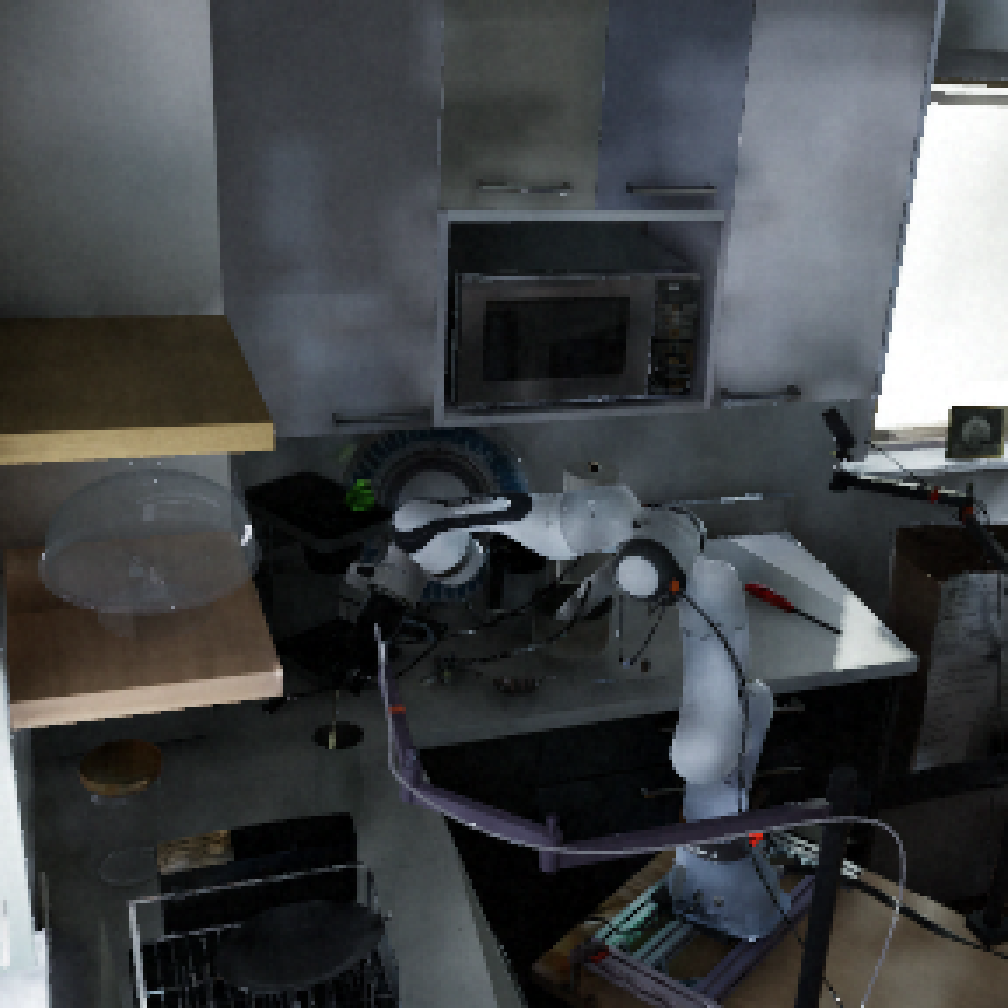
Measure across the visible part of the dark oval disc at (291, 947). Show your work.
Physical size ≈ 22.6 cm
Opposite edges: (214, 960), (384, 932)
Size in pixels = √((384 - 214)² + (960 - 932)²) = 172 px
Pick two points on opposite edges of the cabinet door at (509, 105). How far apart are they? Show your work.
Physical size ≈ 29.2 cm
Opposite edges: (441, 105), (602, 105)
Size in pixels = 602 - 441 = 161 px
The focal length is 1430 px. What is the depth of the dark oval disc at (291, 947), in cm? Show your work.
Depth = focal length × physical size / size in pixels = 1430 × 22.6 / 172 = 187.9 cm
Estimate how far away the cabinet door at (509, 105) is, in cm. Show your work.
Depth = focal length × physical size / size in pixels = 1430 × 29.2 / 161 = 259.4 cm
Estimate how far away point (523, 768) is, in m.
2.845
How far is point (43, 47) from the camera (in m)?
1.828
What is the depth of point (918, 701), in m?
3.436
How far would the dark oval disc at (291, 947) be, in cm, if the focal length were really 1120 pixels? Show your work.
Depth = focal length × physical size / size in pixels = 1120 × 22.6 / 172 = 147.2 cm
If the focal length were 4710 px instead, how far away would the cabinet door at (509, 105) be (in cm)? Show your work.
Depth = focal length × physical size / size in pixels = 4710 × 29.2 / 161 = 854.2 cm
